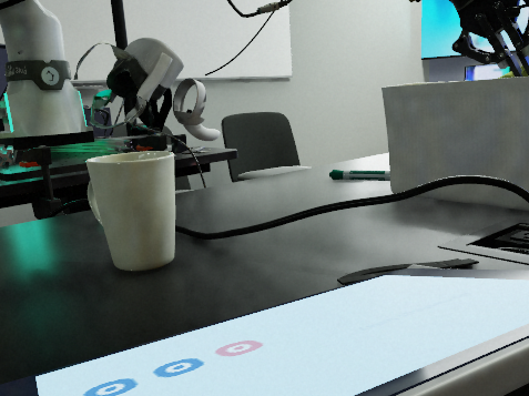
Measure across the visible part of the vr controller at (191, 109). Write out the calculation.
Real span ≈ 14.0 cm
Edge pixels: (182, 81), (202, 140)
Apparent span = sqrt((202 - 182)^2 + (140 - 81)^2) = 62 px
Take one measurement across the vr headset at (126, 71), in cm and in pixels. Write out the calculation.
Real span ≈ 19.2 cm
Edge pixels: (92, 103), (160, 40)
Apparent span = sqrt((160 - 92)^2 + (103 - 40)^2) = 93 px
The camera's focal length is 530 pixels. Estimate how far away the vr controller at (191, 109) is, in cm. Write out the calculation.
Depth = focal length * real span / apparent span = 530 * 14.0 / 62 = 119.7 cm
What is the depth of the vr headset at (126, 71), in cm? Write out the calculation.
Depth = focal length * real span / apparent span = 530 * 19.2 / 93 = 109.4 cm
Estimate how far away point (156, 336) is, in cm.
36.9
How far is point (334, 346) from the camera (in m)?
0.204
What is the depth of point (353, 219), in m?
0.674
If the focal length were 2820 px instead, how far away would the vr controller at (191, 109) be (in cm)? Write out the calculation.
Depth = focal length * real span / apparent span = 2820 * 14.0 / 62 = 636.8 cm
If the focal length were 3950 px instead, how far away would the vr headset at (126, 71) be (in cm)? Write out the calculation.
Depth = focal length * real span / apparent span = 3950 * 19.2 / 93 = 815.5 cm
